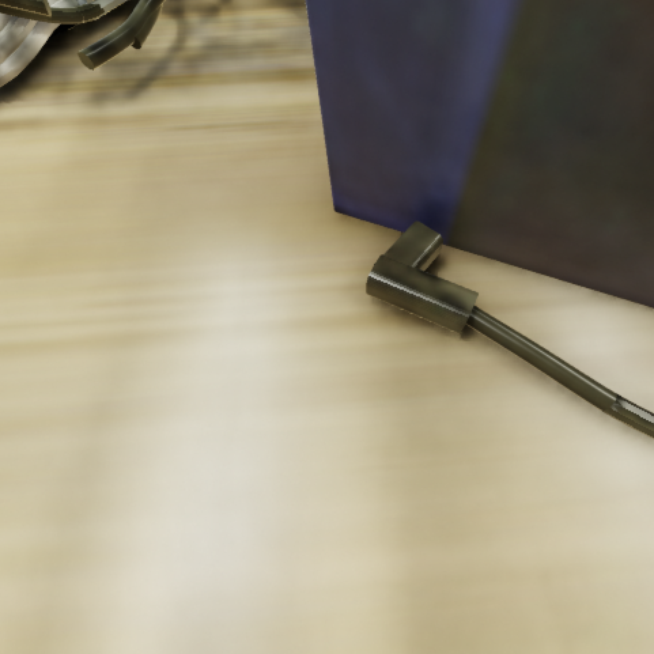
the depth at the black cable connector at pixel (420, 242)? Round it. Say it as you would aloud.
Eight centimetres.
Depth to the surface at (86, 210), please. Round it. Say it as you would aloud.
Eleven centimetres.
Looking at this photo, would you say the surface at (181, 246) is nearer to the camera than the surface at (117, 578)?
No.
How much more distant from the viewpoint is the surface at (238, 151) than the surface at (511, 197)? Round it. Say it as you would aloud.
Five centimetres.
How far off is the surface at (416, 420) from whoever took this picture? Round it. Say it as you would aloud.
Seven centimetres.
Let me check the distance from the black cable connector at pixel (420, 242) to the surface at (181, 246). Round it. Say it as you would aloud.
Seven centimetres.
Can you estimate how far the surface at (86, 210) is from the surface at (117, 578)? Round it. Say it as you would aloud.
Eleven centimetres.
